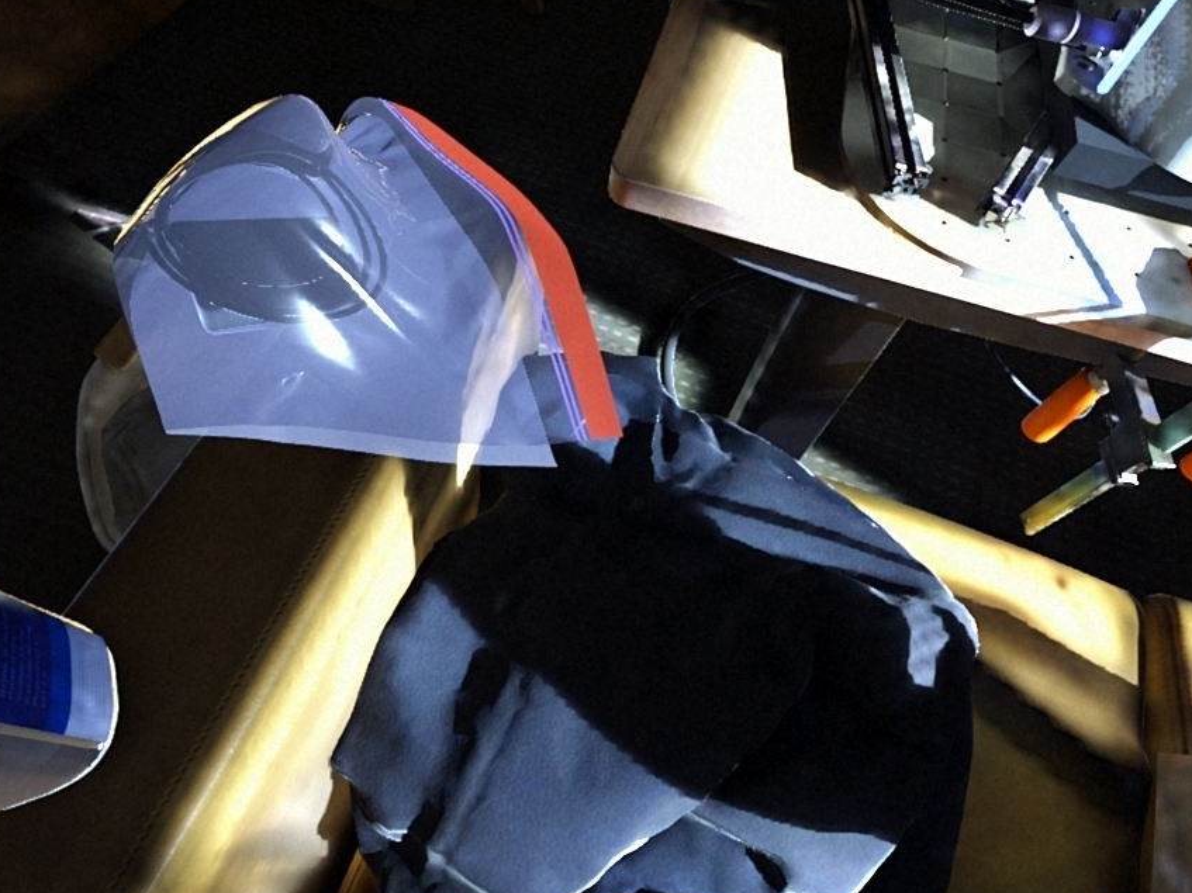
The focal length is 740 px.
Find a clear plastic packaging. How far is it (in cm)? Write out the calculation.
Position in the image: (246, 322)
Edge pixels: (112, 250), (583, 297)
Apparent size = √((583 − 112)² + (297 − 250)²) = 473 px
Real size ≈ 21.0 cm
Depth = focal length × real size / apparent size = 740 × 21.0 / 473 = 32.9 cm
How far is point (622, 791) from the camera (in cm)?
38.5
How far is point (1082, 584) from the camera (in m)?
0.67
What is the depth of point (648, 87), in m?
0.51
